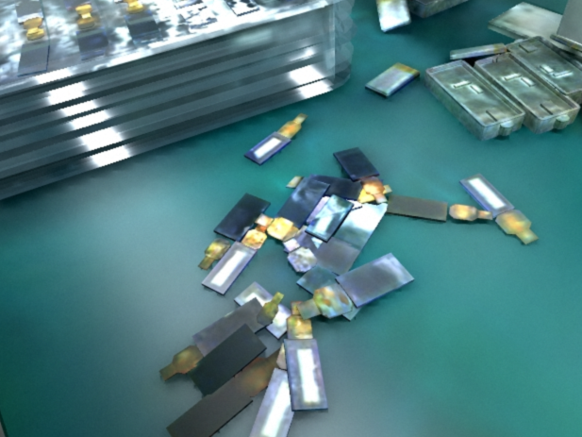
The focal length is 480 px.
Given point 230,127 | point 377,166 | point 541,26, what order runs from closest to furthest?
point 377,166, point 230,127, point 541,26

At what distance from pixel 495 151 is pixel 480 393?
131 millimetres

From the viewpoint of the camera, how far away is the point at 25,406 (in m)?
0.176

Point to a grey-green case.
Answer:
(556, 68)

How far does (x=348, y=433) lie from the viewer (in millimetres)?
161

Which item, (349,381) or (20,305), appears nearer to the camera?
(349,381)

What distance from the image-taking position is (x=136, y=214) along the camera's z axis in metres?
0.236

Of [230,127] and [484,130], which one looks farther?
[230,127]

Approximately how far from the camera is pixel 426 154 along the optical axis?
249 millimetres

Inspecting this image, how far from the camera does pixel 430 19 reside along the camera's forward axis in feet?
1.121

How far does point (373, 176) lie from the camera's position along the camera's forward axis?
23.3 centimetres

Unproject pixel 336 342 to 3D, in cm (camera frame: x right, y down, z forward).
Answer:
(1.7, 4.7, 18.3)

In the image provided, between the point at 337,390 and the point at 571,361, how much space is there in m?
0.085

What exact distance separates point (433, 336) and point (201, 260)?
10.3cm

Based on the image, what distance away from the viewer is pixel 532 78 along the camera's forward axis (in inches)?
10.68

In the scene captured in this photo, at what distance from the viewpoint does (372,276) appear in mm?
198

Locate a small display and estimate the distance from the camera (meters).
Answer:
(357,160), 0.244 meters

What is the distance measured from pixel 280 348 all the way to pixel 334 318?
2.5 centimetres

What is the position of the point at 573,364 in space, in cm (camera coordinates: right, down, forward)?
(10.1, 5.2, 17.1)
